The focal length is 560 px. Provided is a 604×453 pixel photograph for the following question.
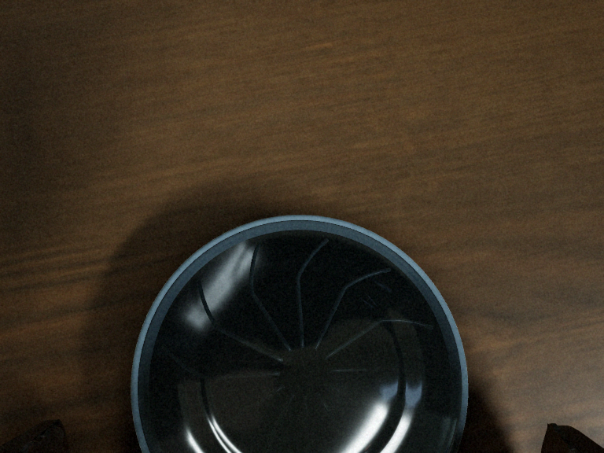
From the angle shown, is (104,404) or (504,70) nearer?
(104,404)

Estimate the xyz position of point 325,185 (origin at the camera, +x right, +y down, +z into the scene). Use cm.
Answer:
(0.5, -0.9, 12.4)

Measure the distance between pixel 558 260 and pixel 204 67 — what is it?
0.298 feet

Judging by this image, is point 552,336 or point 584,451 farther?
point 552,336

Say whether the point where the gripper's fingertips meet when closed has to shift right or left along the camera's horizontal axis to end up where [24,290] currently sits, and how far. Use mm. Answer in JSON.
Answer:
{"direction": "left", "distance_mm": 58}

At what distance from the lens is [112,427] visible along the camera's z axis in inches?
4.25

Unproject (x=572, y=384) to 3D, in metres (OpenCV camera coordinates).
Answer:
(0.054, 0.031, 0.111)

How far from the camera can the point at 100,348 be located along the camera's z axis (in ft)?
0.369

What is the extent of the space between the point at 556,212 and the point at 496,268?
1.9 cm

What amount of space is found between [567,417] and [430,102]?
7.3cm

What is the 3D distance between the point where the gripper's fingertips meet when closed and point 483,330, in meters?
0.045

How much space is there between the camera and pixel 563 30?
0.137m

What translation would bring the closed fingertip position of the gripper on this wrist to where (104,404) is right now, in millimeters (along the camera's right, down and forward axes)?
(-39, -6, 13)

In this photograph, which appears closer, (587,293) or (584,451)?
(584,451)

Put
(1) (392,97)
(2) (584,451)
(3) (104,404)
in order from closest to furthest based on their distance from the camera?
1. (2) (584,451)
2. (3) (104,404)
3. (1) (392,97)

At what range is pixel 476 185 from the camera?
0.407 feet

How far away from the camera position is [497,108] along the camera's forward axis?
130mm

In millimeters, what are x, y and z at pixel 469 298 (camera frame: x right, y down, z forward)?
(35, 15, 116)

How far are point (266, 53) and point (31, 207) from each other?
0.064 metres

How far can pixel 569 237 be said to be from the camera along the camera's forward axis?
12.1 centimetres

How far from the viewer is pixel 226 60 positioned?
0.133 m

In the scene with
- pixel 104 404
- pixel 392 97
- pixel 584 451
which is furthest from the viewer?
pixel 392 97

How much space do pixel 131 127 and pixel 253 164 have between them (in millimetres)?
29

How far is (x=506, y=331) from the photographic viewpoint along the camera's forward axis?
0.114 metres

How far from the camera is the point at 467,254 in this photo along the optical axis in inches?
4.69
